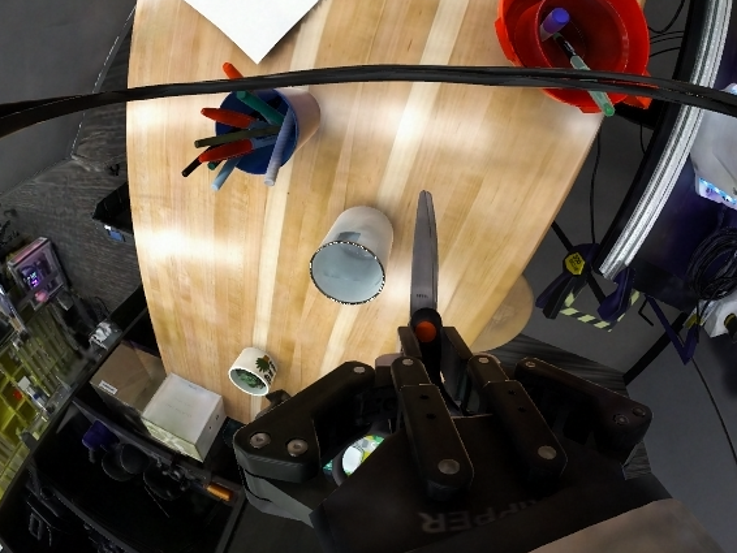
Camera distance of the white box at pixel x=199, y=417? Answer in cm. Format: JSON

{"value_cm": 65.0}

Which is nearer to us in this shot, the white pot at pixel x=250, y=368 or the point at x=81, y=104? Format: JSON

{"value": "point at x=81, y=104"}

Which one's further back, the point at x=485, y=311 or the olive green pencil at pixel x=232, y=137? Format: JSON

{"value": "point at x=485, y=311"}

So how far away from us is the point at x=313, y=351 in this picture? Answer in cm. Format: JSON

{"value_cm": 54.2}

